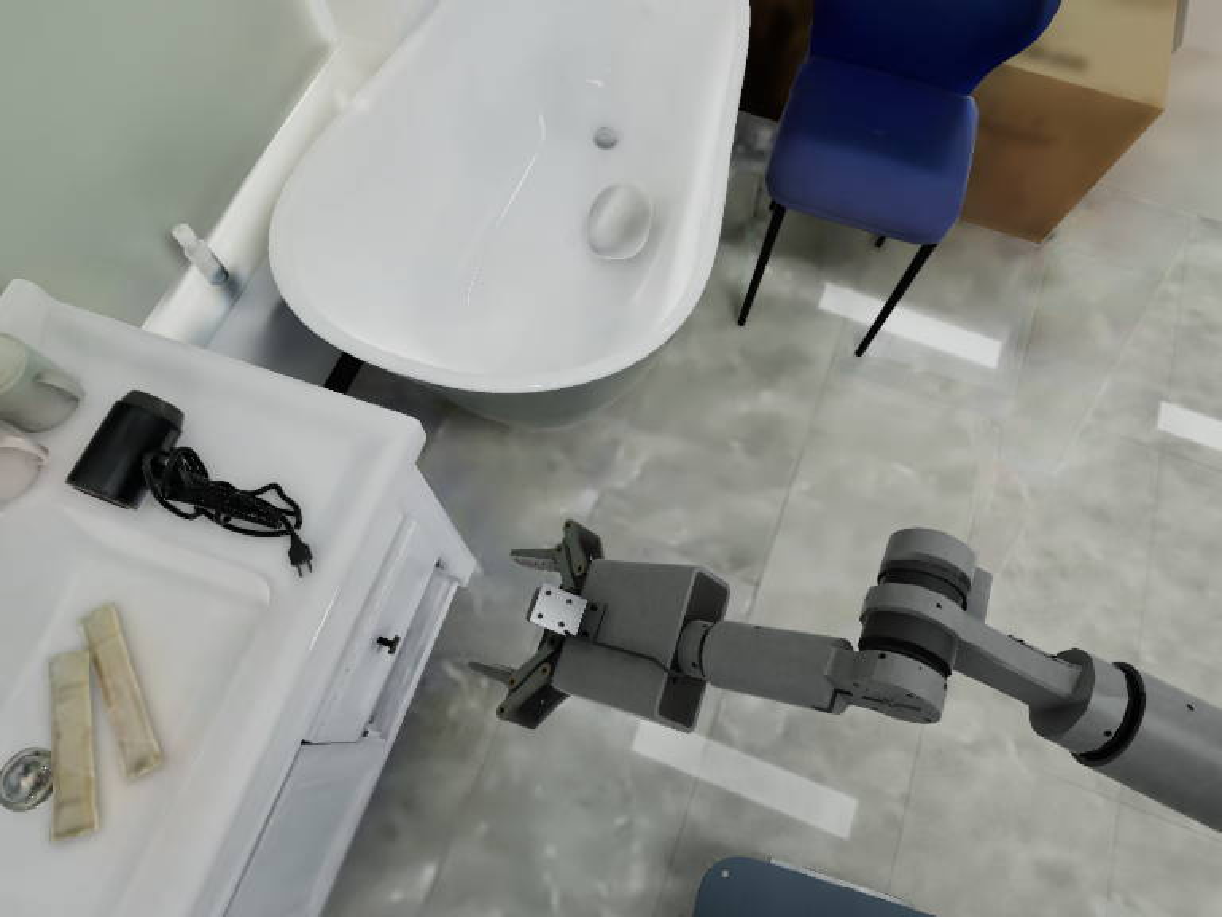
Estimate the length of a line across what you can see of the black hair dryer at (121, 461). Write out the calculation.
Real span ≈ 12.3 cm
Opposite edges: (99, 499), (159, 398)
Span in the image = √((159 - 99)² + (499 - 398)²) = 117 px
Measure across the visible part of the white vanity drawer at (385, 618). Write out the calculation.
Real span ≈ 29.6 cm
Opposite edges: (329, 743), (424, 533)
Span in the image = √((424 - 329)² + (743 - 533)²) = 230 px
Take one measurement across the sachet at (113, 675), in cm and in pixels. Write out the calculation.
Real span ≈ 20.8 cm
Opposite edges: (93, 611), (144, 773)
Span in the image = √((144 - 93)² + (773 - 611)²) = 170 px
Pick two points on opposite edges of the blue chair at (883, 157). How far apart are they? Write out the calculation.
Real span ≈ 38.5 cm
Opposite edges: (778, 129), (967, 181)
Span in the image = √((967 - 778)² + (181 - 129)²) = 196 px
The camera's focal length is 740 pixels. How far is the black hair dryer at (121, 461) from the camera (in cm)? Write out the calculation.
Distance = focal length · real span / span in the image = 740 · 12.3 / 117 = 77.8 cm
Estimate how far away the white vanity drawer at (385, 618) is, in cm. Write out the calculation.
Distance = focal length · real span / span in the image = 740 · 29.6 / 230 = 95.2 cm
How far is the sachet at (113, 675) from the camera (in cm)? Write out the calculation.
Distance = focal length · real span / span in the image = 740 · 20.8 / 170 = 90.5 cm
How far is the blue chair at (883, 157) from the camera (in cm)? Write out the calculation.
Distance = focal length · real span / span in the image = 740 · 38.5 / 196 = 145.4 cm
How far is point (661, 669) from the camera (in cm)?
44.1
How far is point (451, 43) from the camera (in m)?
1.47
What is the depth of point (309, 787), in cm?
97.0
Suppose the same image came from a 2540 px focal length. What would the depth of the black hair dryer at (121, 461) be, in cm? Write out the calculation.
Distance = focal length · real span / span in the image = 2540 · 12.3 / 117 = 267.0 cm
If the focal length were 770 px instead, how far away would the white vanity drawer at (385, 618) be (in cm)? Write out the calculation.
Distance = focal length · real span / span in the image = 770 · 29.6 / 230 = 99.1 cm
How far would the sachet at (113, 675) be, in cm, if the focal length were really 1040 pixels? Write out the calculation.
Distance = focal length · real span / span in the image = 1040 · 20.8 / 170 = 127.2 cm
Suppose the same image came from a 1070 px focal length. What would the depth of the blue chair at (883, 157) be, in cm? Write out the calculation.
Distance = focal length · real span / span in the image = 1070 · 38.5 / 196 = 210.2 cm
